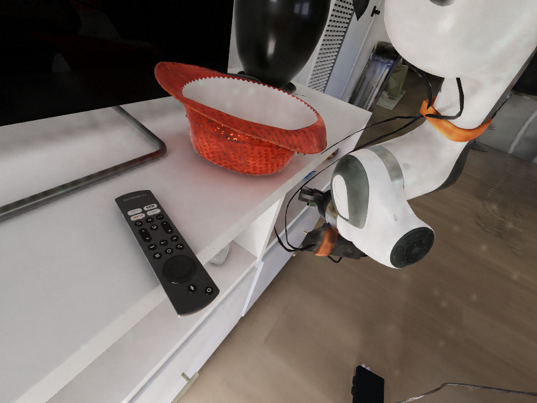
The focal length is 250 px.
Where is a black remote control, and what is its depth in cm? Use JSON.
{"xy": [141, 219], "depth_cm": 25.0}
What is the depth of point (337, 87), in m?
2.234
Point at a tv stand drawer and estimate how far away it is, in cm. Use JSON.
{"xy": [275, 260], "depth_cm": 66.4}
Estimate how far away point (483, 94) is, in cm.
25.1
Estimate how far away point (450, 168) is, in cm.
34.0
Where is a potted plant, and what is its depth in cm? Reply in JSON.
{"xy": [292, 24], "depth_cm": 54.3}
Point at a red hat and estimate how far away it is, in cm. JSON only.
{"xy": [262, 115], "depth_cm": 43.4}
